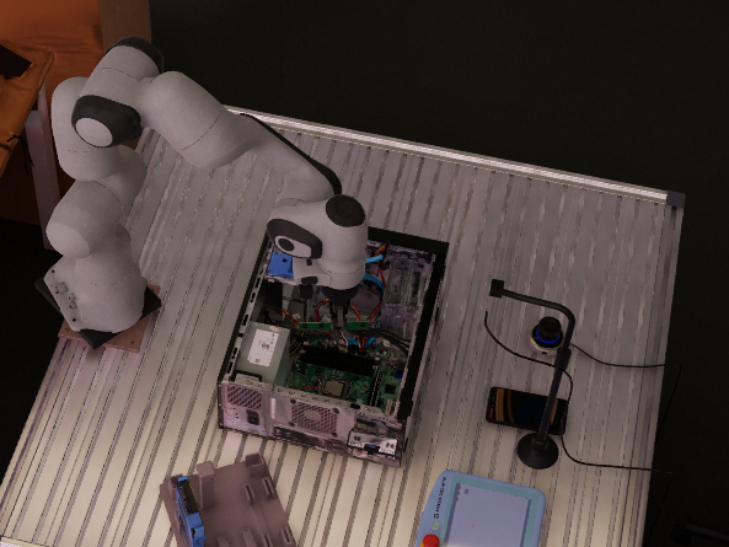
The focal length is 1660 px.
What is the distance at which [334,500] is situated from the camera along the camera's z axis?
10.399 feet

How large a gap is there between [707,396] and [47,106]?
1820mm

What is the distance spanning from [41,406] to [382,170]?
936 millimetres

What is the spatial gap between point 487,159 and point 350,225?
903mm

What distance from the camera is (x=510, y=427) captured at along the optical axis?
328.3 centimetres

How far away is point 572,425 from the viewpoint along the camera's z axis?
329.3 cm

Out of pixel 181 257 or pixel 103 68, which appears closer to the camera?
pixel 103 68

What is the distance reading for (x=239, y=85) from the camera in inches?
189.90

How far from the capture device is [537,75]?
16.117 feet

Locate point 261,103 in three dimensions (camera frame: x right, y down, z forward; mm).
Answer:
(-299, -491, 4784)

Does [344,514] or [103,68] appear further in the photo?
[344,514]

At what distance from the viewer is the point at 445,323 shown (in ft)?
11.24

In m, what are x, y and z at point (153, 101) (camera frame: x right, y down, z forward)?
(-0.355, -0.289, 2.771)

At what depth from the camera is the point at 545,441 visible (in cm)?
320.5

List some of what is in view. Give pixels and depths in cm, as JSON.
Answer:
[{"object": "disk", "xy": [183, 491], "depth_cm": 298.5}, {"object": "parts holder", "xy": [247, 542], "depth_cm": 308.0}, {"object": "knob", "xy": [540, 334], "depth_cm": 338.1}]

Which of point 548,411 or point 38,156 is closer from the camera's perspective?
point 548,411

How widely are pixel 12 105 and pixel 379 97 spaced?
1.35 m

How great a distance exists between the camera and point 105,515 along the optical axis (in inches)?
122.60
